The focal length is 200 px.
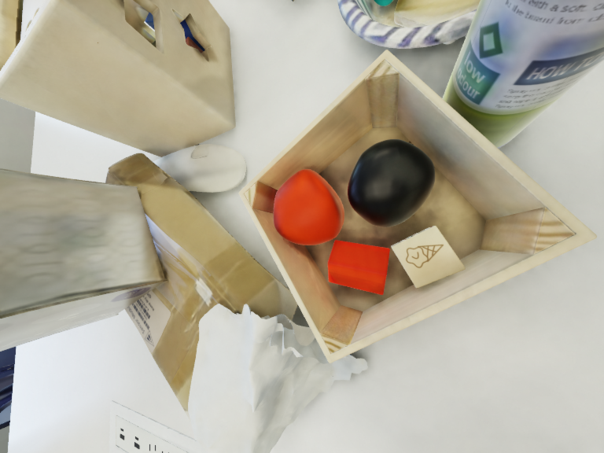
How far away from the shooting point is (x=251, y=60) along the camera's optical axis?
0.777ft

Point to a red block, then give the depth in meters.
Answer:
(365,270), 0.134 meters

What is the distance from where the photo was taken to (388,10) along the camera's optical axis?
0.173 meters

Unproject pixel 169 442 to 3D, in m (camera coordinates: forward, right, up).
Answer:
(0.250, -0.169, -0.275)

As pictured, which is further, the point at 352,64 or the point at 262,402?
the point at 352,64

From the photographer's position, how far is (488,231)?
127 mm

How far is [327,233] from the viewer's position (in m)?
0.145

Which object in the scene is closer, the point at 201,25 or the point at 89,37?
the point at 89,37

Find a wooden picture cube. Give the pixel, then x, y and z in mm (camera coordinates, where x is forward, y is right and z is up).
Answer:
[430,247], at (122, 80, -13)

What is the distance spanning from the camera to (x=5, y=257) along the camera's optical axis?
0.122 m

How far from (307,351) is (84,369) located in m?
0.481

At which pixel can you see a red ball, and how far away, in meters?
(318, 212), 0.136 meters

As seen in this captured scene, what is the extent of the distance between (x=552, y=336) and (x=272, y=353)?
0.178 meters

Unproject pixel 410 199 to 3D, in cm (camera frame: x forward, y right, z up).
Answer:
(12.2, 6.7, 1.7)

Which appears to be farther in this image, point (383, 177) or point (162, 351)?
point (162, 351)

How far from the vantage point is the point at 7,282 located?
0.118 m

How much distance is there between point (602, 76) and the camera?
120 mm

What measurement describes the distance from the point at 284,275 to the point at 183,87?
192 millimetres

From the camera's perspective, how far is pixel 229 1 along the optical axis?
25.9 cm

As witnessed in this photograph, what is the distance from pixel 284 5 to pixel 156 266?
1.027 ft

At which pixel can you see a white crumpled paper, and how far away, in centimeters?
[248, 386], 13.7 centimeters

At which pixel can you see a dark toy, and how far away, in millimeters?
(399, 174), 116 millimeters
